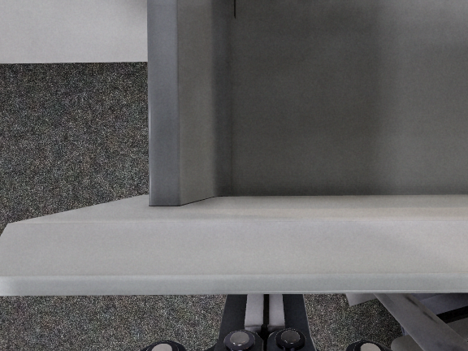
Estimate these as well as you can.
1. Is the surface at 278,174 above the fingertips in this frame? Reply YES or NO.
YES
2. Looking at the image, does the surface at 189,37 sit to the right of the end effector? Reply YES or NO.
NO
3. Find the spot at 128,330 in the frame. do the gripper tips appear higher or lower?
higher
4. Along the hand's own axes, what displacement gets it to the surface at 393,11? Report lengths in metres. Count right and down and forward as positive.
[0.074, -0.106, 0.125]
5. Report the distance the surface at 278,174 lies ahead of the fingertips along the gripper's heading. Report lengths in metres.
0.102
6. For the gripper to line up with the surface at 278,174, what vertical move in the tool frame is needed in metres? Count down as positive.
-0.015
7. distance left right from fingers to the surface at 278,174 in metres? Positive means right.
0.008
